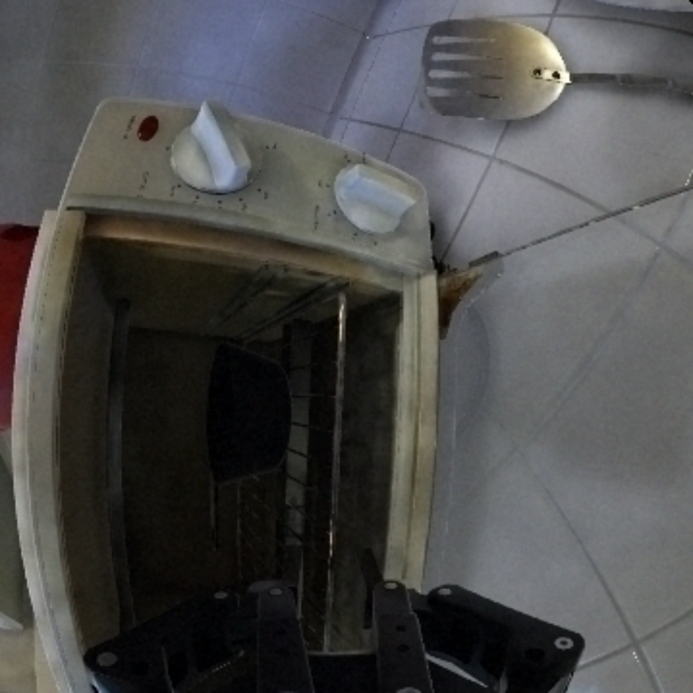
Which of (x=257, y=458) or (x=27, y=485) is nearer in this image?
(x=27, y=485)

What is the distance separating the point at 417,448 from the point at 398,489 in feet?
0.075

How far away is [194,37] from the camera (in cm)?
25.3

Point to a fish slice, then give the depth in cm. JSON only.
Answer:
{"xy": [529, 93], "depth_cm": 14.4}

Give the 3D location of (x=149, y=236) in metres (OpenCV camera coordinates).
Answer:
(-0.075, -0.044, 0.121)

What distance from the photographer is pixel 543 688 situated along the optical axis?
5.3cm

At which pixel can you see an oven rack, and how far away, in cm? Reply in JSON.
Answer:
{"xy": [331, 583], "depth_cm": 14.8}

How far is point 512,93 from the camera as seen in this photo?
151 mm

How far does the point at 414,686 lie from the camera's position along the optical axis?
53mm

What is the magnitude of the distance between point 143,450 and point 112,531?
11.1 centimetres

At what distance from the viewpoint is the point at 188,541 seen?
0.925 ft

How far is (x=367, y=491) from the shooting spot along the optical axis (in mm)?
189

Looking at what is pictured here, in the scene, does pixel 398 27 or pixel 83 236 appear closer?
pixel 83 236

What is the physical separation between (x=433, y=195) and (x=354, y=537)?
221 mm

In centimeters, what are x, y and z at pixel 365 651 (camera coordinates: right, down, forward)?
(0.8, 8.2, 7.4)

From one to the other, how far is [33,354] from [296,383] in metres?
0.173

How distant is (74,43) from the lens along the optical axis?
0.652 ft

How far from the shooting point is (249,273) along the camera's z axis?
0.532 feet

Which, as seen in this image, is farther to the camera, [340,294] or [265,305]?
[265,305]
